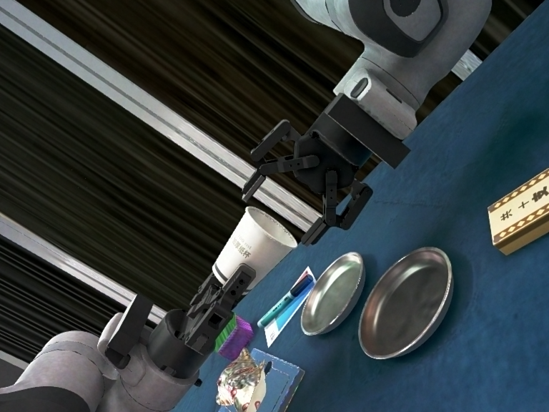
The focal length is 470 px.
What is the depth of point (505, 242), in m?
0.421
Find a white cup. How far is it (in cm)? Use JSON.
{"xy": [259, 236], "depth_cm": 51.2}
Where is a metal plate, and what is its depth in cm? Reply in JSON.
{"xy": [412, 310], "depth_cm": 49.9}
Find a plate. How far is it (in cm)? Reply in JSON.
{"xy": [321, 301], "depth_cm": 71.0}
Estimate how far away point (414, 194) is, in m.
0.667
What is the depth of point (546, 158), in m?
0.467
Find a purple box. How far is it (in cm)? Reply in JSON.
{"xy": [243, 338], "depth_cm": 87.4}
